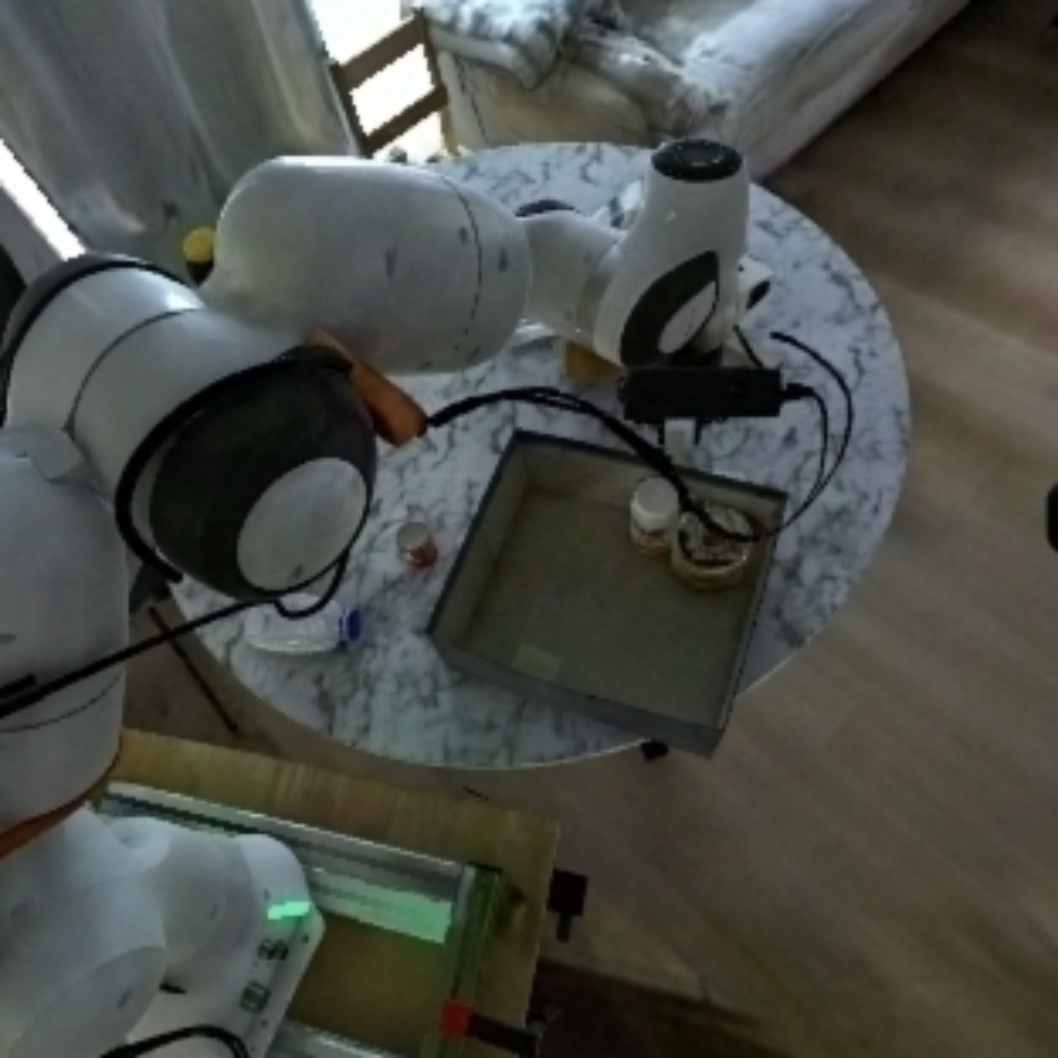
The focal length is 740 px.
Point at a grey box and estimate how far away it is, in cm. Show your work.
Position in the image: (595, 615)
Edges: (464, 537), (752, 633)
Size in pixels = √((752 - 464)² + (633 - 537)²) = 304 px
Real size ≈ 33.7 cm
Depth = focal length × real size / size in pixels = 740 × 33.7 / 304 = 82.0 cm
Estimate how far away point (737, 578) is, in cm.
83.5
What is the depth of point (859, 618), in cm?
154.8
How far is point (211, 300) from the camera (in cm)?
34.6
